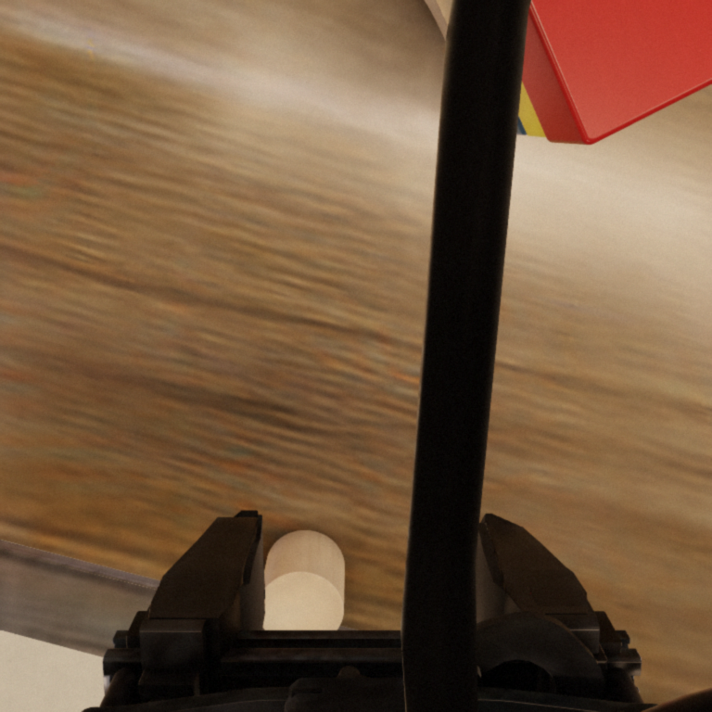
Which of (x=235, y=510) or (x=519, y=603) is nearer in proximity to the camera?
(x=519, y=603)

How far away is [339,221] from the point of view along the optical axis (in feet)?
0.89

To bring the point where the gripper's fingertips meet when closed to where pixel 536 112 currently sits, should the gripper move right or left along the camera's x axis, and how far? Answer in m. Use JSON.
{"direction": "right", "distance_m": 0.035}

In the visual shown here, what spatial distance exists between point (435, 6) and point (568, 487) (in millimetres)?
169

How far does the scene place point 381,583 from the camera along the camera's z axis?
30.8cm

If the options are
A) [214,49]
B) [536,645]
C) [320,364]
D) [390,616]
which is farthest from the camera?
[390,616]

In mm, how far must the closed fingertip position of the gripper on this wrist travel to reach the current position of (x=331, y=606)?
84

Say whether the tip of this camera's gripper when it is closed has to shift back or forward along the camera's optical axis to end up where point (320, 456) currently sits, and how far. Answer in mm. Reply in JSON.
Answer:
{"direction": "forward", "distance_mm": 94}

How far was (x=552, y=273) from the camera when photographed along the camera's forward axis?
10.91 inches

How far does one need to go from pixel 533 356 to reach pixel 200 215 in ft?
0.40

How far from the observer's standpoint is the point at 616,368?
0.29 m

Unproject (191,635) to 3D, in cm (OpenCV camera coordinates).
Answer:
(-3.0, 5.0, 14.8)

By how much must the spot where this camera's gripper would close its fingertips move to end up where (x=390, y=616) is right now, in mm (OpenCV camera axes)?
(10, 49, 111)

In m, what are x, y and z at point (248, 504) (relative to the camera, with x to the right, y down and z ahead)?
(-0.039, 0.054, 0.299)

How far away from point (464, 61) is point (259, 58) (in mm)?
229

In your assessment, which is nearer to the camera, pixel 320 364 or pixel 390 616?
pixel 320 364

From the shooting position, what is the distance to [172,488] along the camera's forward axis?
29.7 cm

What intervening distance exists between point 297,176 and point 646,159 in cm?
11.4

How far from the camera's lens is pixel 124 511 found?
11.79 inches

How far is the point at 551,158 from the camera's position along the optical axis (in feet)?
0.88

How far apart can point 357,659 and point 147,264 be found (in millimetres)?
166

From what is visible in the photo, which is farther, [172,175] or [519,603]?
[172,175]

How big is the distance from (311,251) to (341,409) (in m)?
0.06

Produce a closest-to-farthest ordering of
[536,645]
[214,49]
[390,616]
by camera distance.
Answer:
[536,645] < [214,49] < [390,616]

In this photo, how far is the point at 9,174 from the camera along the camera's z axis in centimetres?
26.8

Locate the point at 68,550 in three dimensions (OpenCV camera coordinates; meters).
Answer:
(-0.106, 0.072, 0.304)

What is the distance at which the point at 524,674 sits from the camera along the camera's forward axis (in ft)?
0.50
